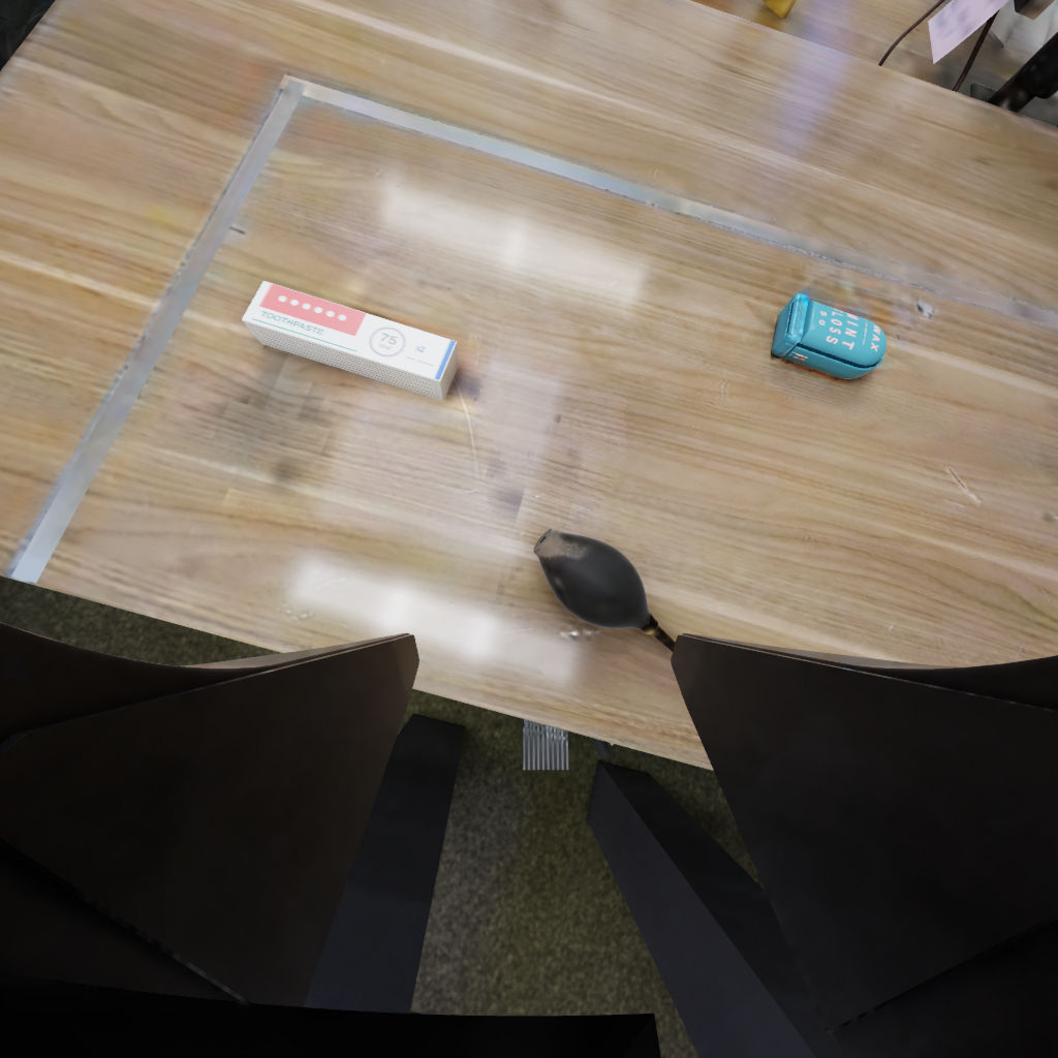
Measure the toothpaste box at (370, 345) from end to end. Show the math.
Actual size ~ 15.2 cm
Edge pixels: (248, 307), (455, 372)
Size in pixels = sqrt((455 - 248)**2 + (372 - 307)**2) = 217 px
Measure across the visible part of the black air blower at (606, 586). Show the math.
Actual size ~ 5.1 cm
Edge pixels: (594, 624), (619, 551)
Size in pixels = sqrt((619 - 594)**2 + (624 - 551)**2) = 77 px
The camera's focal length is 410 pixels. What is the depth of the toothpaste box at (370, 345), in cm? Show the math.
Distance from the camera = focal length * actual size / size in pixels = 410 * 15.2 / 217 = 28.7 cm
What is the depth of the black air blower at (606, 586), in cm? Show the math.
Distance from the camera = focal length * actual size / size in pixels = 410 * 5.1 / 77 = 27.2 cm
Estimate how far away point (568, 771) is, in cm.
108.0
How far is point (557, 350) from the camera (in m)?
0.344
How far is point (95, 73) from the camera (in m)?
0.353
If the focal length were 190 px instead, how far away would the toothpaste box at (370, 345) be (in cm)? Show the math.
Distance from the camera = focal length * actual size / size in pixels = 190 * 15.2 / 217 = 13.3 cm
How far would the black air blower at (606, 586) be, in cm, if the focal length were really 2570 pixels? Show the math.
Distance from the camera = focal length * actual size / size in pixels = 2570 * 5.1 / 77 = 170.2 cm
